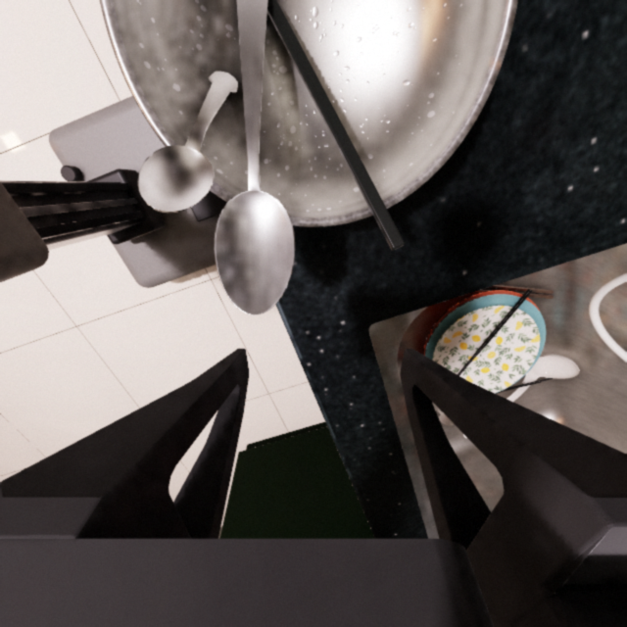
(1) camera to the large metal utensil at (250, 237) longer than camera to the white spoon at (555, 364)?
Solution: no
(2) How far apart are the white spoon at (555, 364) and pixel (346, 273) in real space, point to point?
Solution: 572 millimetres
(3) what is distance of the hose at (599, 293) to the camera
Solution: 416 millimetres
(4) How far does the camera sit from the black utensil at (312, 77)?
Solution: 160 millimetres
